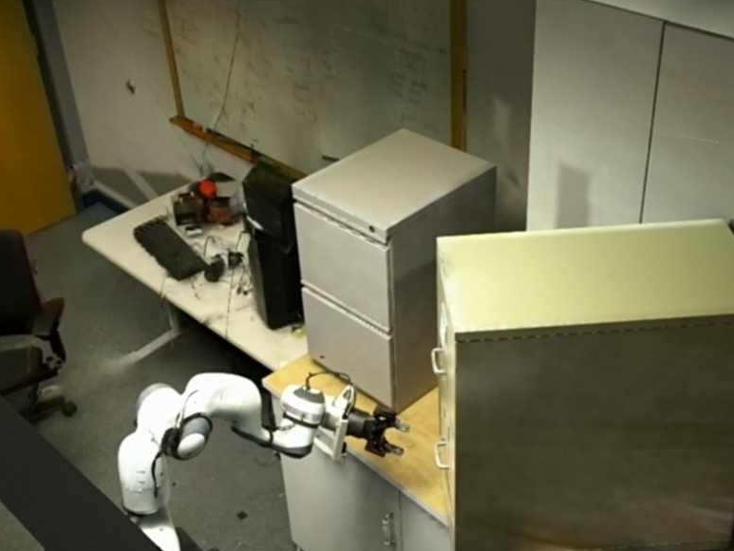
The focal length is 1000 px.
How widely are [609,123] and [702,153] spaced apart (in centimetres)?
27.0

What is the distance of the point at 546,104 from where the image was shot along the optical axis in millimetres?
2747

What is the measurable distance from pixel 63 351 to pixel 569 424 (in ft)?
8.033

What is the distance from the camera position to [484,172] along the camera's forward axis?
290.9 centimetres

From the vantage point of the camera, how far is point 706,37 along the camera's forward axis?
7.568 feet

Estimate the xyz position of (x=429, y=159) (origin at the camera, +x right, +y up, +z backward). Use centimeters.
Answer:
(18.7, 34.7, -298.7)

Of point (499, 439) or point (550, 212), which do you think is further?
point (550, 212)

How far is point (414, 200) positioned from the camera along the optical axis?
2791mm

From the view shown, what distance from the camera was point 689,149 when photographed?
2475mm

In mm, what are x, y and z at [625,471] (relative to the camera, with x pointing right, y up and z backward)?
(623, -473, -2415)

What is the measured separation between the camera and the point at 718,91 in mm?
2347

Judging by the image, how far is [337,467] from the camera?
3154 mm

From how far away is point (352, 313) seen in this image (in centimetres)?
298.8

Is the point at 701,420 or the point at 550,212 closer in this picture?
the point at 701,420

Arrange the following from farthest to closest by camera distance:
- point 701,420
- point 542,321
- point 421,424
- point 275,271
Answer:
point 275,271, point 421,424, point 701,420, point 542,321

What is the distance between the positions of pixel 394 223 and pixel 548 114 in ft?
1.731

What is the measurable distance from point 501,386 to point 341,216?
0.780m
